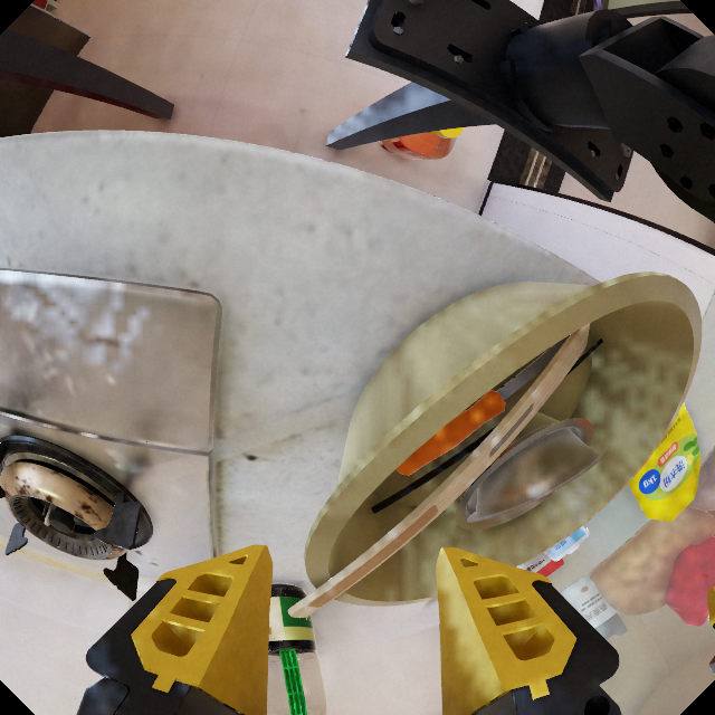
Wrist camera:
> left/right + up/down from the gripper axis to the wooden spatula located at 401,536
right 3 cm / down 7 cm
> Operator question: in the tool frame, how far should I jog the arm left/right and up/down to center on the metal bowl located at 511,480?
right 12 cm / down 7 cm
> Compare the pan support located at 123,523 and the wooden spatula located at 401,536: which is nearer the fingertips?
the wooden spatula
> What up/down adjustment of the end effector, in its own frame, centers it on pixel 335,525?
down 2 cm
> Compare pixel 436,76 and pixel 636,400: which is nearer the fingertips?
pixel 436,76
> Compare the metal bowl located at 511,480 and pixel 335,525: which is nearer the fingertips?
pixel 335,525
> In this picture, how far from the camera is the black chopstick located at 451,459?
27 cm
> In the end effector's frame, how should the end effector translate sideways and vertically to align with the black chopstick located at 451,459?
right 8 cm / down 7 cm
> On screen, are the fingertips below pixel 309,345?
yes
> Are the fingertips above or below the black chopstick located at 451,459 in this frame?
below
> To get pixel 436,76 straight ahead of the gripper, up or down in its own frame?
up
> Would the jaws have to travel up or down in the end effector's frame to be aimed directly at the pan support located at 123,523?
down
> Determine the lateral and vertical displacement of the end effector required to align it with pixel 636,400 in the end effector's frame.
right 27 cm / down 2 cm
